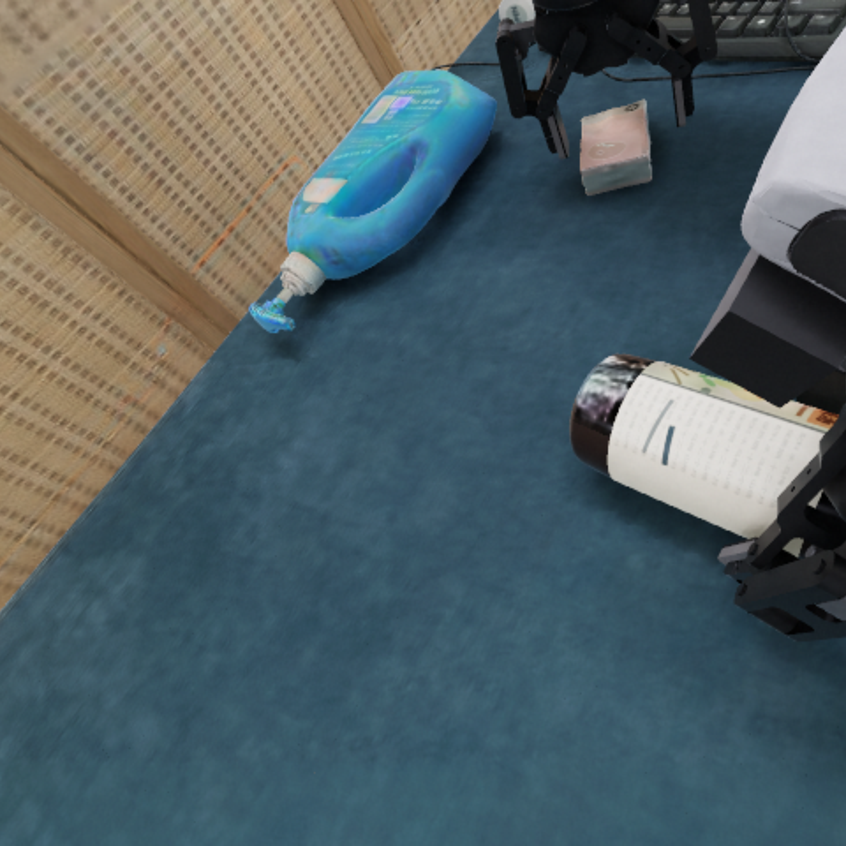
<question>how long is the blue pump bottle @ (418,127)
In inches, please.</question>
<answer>Approximately 8.6 inches</answer>
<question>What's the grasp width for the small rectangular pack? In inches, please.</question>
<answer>Approximately 2.1 inches</answer>
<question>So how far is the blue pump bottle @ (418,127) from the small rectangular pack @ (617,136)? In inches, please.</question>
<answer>Approximately 6.7 inches</answer>
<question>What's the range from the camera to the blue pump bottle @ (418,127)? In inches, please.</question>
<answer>Approximately 19.7 inches</answer>
